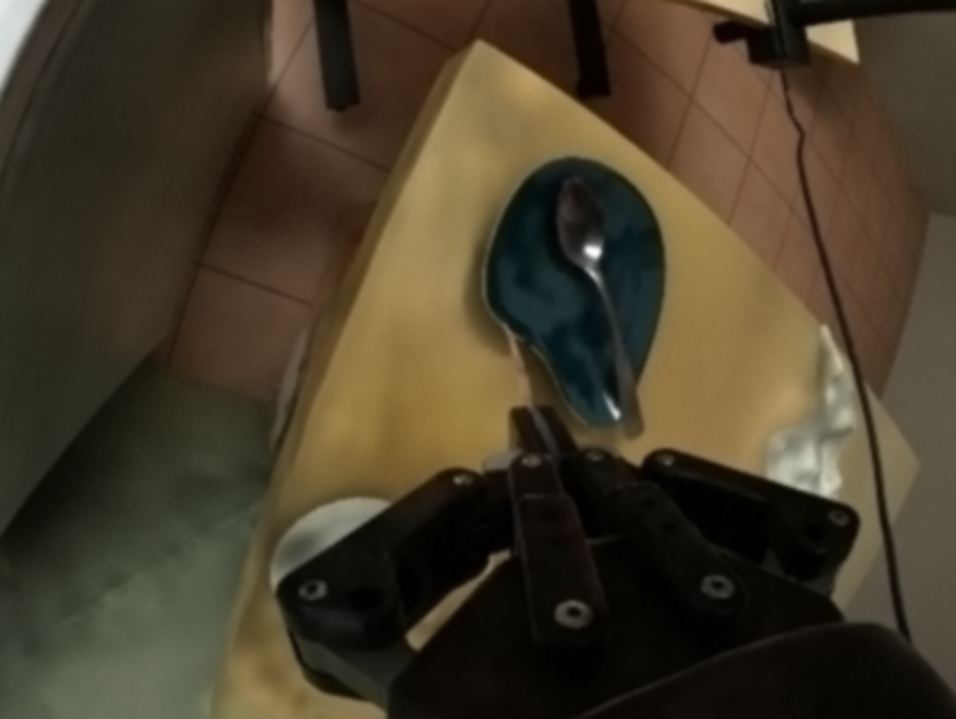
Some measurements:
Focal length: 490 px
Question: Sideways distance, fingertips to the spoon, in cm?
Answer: Just about 4.2 cm to the right.

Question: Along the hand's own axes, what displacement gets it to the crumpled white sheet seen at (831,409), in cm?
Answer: The gripper should go 36.3 cm to the right, 8.0 cm down and 19.0 cm forward.

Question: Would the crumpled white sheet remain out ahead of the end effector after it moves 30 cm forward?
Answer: No.

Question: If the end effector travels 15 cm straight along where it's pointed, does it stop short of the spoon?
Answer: No.

